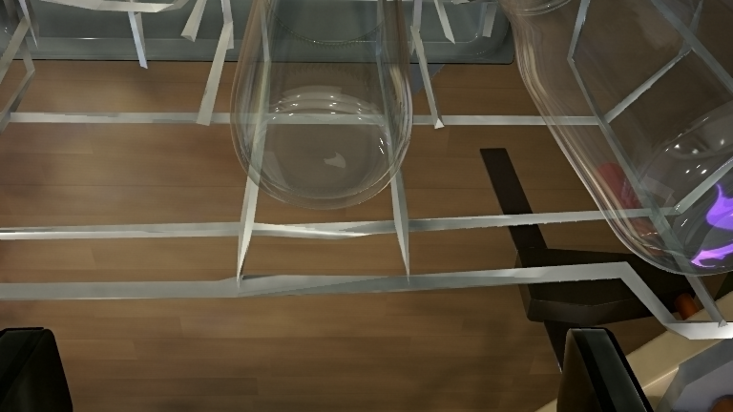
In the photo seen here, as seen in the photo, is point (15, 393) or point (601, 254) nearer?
point (15, 393)

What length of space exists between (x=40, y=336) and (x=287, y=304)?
1.210m

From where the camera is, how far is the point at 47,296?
0.232 meters

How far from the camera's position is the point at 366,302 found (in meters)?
1.310

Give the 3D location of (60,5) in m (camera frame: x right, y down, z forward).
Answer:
(-0.318, -0.209, 0.702)

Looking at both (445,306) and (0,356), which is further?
(445,306)

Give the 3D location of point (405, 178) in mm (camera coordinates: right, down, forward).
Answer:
(64, -45, 1124)

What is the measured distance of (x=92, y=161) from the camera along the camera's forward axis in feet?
3.515

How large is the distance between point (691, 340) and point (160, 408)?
1.396 metres

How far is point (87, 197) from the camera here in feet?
3.662

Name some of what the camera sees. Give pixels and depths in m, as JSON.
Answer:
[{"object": "tumbler", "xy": [301, 87], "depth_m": 0.228}]

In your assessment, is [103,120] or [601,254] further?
[601,254]

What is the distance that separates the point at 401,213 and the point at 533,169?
0.905 m

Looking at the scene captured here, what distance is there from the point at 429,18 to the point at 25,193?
75.3 centimetres

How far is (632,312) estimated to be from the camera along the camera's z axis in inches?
13.63

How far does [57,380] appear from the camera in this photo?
0.377ft

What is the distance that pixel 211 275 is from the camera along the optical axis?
1.242 meters

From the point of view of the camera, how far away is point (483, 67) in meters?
1.000
